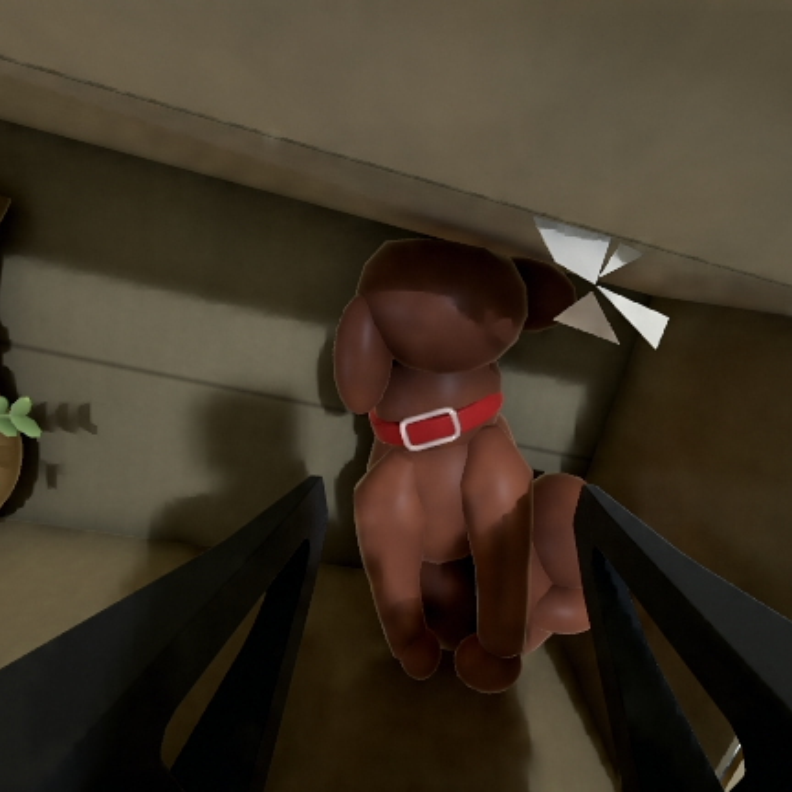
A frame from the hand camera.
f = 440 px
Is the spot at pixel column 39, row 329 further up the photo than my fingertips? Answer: yes
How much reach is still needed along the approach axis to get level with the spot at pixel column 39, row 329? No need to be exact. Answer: 6 cm
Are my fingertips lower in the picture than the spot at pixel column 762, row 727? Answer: no
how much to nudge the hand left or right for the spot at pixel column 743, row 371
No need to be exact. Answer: right 8 cm
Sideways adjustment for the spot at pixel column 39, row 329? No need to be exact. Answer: left 14 cm
